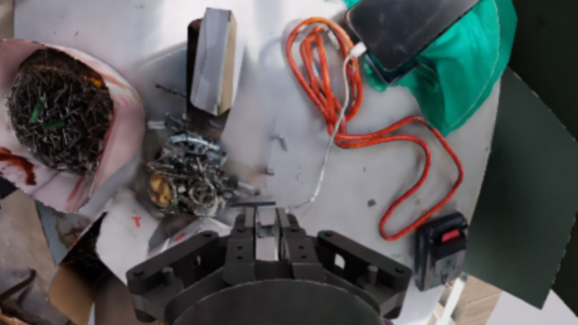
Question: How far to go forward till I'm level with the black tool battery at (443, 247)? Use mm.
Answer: 90 mm.

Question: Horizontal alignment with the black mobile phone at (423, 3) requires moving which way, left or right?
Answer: Right.

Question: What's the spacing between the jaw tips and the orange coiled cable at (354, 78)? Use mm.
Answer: 180 mm.

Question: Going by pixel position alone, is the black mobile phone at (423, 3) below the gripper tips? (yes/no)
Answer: No.

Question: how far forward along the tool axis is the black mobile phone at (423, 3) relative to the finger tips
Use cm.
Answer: 8.0 cm.

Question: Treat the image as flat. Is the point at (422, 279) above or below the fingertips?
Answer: Below.

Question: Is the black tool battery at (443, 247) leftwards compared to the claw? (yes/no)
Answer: No.

